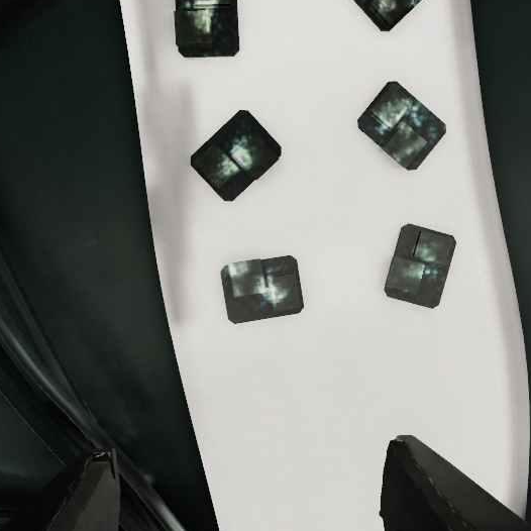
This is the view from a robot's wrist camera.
[request] Is the white paper sheet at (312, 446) right of the gripper or left of it? Format: JSON
[reply] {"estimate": "right"}
[request] Is the white paper sheet still farther away than 9 centimetres along the line the tool tip is pointing? Format: JSON
[reply] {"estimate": false}
[request] Depth estimate for the surface at (342, 145), please. (in centimeters) Format: JSON
[reply] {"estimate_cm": 17.1}
[request] Distance, please: fingertips to the surface at (169, 386). (in centimeters) Format: JSON
[reply] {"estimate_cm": 8.0}
[request] What left-right shift would put the TCP in line with the surface at (342, 145)? (in centimeters) Format: JSON Positive means right.
[reply] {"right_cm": 2.7}
